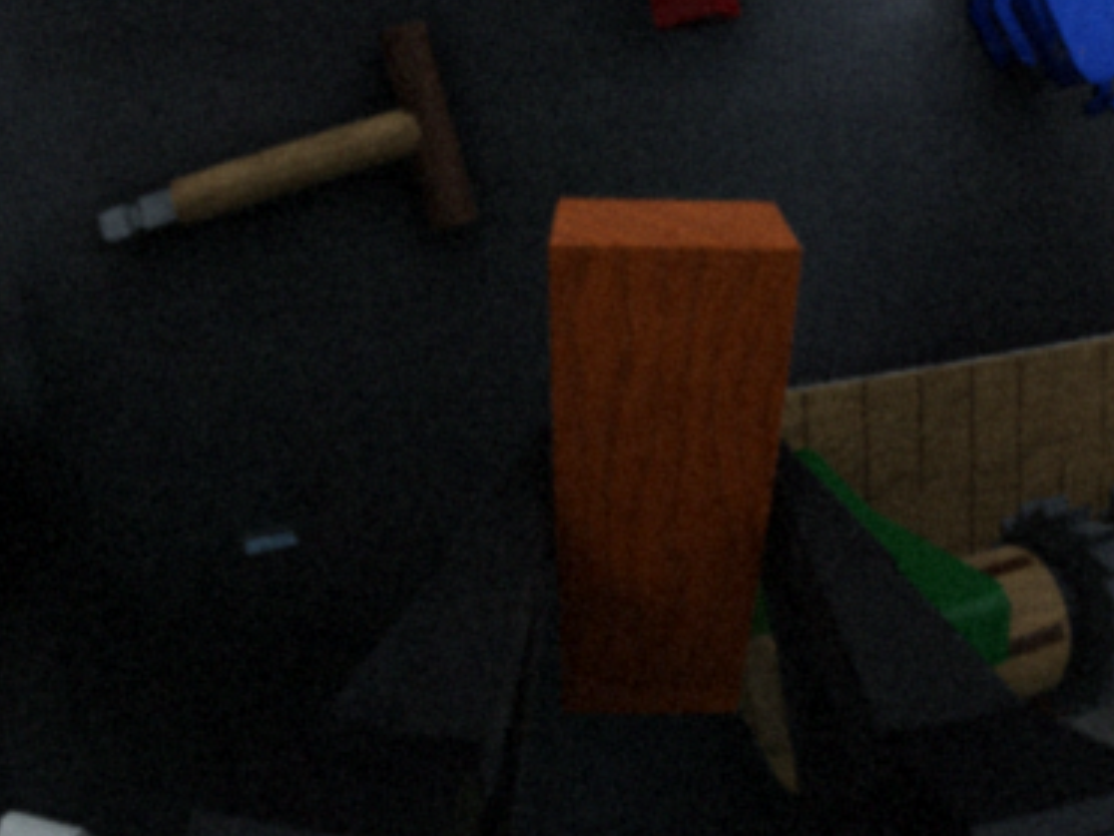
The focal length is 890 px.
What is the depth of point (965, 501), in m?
0.281
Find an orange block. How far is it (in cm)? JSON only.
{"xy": [705, 280], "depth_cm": 10.4}
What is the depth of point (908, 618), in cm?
10.1
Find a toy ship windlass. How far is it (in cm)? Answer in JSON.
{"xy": [1079, 615], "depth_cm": 20.6}
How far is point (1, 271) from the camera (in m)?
0.247
